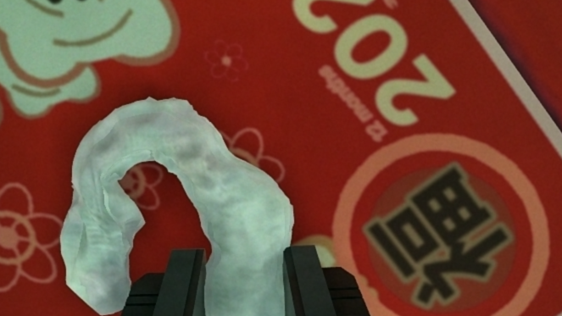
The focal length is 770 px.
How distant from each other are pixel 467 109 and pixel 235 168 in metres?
0.061

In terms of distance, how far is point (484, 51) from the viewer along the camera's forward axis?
0.178m

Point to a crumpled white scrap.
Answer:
[246, 301]

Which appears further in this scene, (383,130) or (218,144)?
(383,130)

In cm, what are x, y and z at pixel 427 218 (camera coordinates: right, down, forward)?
(3.5, 1.4, 18.1)

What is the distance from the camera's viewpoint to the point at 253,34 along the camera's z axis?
17.6 centimetres

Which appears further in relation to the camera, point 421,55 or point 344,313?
point 421,55

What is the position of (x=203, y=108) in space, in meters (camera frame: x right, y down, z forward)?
(-0.018, -0.012, 0.177)

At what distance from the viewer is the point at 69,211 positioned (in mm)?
158

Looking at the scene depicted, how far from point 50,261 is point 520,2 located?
128 mm

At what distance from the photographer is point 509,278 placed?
0.602ft

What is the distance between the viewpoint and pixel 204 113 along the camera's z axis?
0.177m

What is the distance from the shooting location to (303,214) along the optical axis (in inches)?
7.11

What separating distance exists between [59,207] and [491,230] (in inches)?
4.01

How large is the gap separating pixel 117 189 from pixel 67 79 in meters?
0.033

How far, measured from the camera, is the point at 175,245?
18.1 centimetres

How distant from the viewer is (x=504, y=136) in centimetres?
18.0
